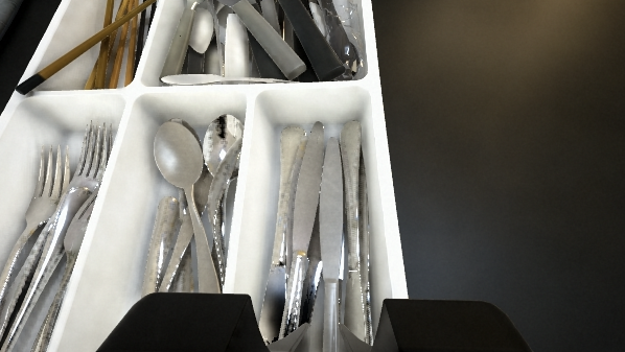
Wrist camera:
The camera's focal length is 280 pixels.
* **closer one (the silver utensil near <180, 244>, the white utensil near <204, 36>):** The silver utensil.
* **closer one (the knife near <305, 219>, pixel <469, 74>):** The knife near <305, 219>.
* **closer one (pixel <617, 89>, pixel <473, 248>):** Pixel <473, 248>.
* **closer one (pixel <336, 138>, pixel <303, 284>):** Pixel <303, 284>.
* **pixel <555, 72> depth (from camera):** 25.6 cm.
